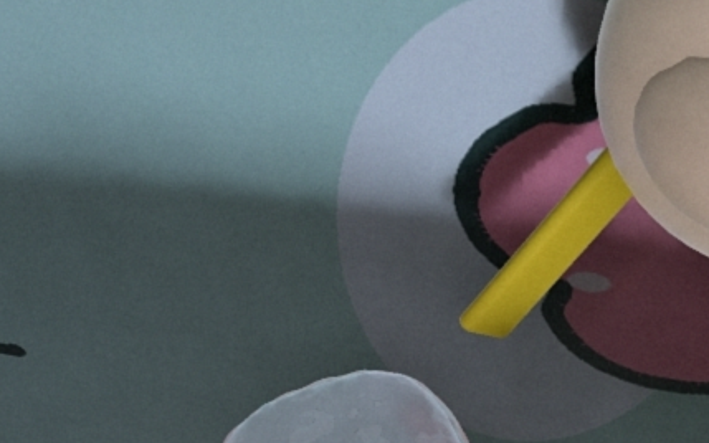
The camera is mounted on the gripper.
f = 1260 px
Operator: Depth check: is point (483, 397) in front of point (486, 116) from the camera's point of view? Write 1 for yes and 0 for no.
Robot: 0
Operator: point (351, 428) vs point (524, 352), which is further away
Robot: point (524, 352)
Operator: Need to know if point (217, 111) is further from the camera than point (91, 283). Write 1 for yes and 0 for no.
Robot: 0
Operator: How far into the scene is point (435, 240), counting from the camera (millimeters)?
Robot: 150 mm
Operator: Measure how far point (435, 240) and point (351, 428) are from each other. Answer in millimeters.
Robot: 27 mm
